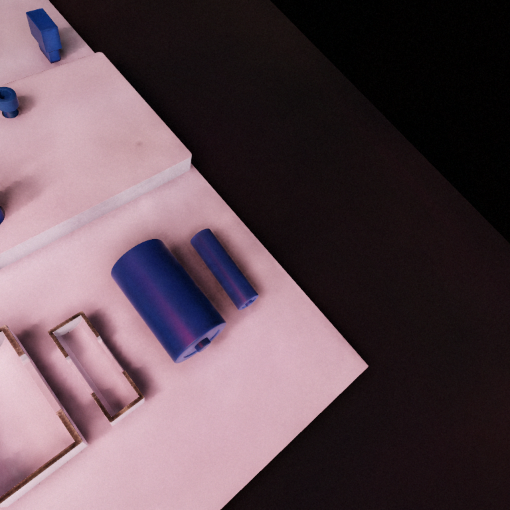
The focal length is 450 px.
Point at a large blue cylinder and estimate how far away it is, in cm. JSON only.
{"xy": [169, 309], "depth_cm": 21.9}
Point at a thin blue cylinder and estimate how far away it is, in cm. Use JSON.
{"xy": [234, 288], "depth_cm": 25.1}
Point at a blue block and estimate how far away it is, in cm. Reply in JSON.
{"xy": [46, 24], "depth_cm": 29.4}
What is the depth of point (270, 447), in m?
0.23
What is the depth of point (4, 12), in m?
0.33
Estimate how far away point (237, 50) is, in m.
0.37
